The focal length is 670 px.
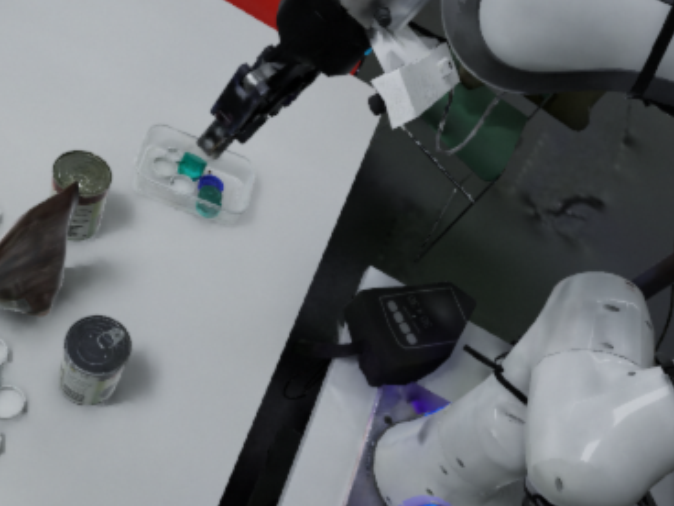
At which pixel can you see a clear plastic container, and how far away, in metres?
(242, 173), 1.105 metres

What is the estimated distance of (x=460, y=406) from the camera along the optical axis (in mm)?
773

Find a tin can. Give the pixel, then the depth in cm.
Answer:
(101,363), 74.3 cm

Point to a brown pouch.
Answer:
[33,244]

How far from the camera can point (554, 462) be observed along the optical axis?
1.899ft

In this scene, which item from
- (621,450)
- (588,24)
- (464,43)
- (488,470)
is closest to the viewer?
(588,24)

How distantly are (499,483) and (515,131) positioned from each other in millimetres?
1422

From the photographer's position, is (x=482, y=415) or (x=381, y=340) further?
(x=381, y=340)

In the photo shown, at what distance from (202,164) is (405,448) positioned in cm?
53.5

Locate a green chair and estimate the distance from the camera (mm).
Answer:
[480, 156], 1874 mm

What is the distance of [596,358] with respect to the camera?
62.2 centimetres

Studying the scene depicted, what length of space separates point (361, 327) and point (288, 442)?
716 mm

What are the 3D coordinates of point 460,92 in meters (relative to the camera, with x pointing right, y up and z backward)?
(0.360, 0.470, -2.003)

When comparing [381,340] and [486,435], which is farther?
[381,340]

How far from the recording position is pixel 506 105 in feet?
6.819

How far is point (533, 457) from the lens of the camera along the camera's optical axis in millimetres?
600

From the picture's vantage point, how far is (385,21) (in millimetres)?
460

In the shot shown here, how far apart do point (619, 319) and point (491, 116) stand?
1.443 meters

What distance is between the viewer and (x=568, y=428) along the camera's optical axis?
1.921 ft

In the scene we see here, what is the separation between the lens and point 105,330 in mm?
766

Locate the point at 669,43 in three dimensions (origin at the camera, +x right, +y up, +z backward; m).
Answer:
(0.168, 0.106, -0.353)

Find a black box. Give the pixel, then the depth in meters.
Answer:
[420,316], 1.000 meters
